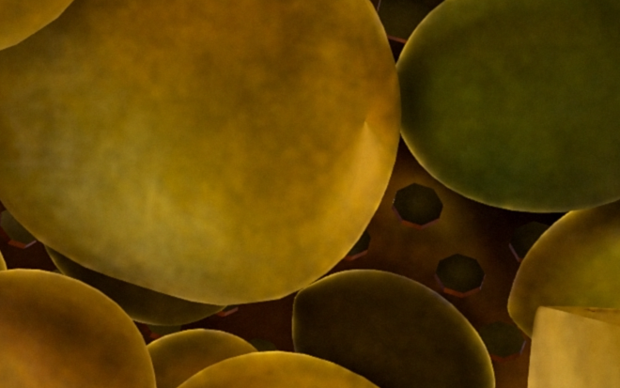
Work out which of the large fruit at (287,107) and pixel (17,265) is closer to the camera.
large fruit at (287,107)
Work out which of pixel (122,291) and pixel (612,379) is closer to the camera.
pixel (612,379)
Work out which of pixel (35,120) and pixel (170,361) is closer to the camera.
pixel (35,120)
Work out which of pixel (383,185) and pixel (255,21) is closer to the camera.
pixel (255,21)
